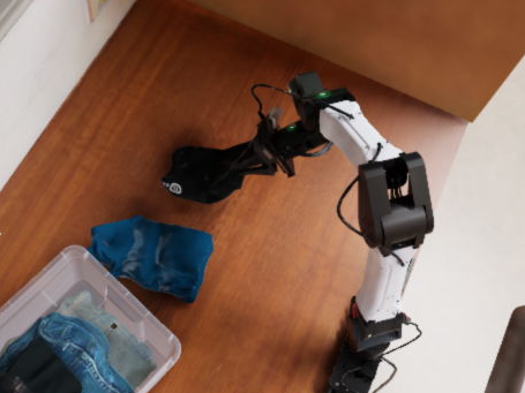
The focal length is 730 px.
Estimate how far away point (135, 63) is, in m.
1.638
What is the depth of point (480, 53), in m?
1.406
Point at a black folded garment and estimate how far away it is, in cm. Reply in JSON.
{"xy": [197, 181], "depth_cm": 142.5}
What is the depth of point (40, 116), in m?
1.507
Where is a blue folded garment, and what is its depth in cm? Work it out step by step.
Location: (181, 270)
Edge pixels: (91, 233), (205, 270)
Apparent span = √((205 − 91)² + (270 − 233)²) = 120 px
Real span ≈ 22.5 cm
Distance = focal length × real span ÷ apparent span = 730 × 22.5 ÷ 120 = 136.9 cm
